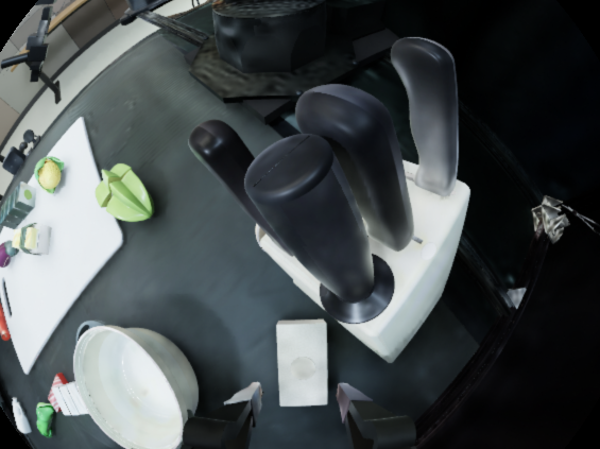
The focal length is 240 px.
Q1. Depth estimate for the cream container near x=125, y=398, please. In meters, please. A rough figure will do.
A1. 0.15 meters.

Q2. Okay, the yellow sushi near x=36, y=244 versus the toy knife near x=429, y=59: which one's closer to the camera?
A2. The toy knife.

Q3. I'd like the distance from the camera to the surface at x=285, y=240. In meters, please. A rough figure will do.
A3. 0.04 meters.

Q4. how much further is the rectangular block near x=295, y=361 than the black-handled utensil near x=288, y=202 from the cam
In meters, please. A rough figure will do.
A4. 0.13 meters.

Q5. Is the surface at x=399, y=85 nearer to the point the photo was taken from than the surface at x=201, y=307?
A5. No.

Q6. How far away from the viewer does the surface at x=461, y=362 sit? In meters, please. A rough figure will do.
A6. 0.18 meters.

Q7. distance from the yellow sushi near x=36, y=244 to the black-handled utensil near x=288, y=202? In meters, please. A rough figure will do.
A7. 0.36 meters.

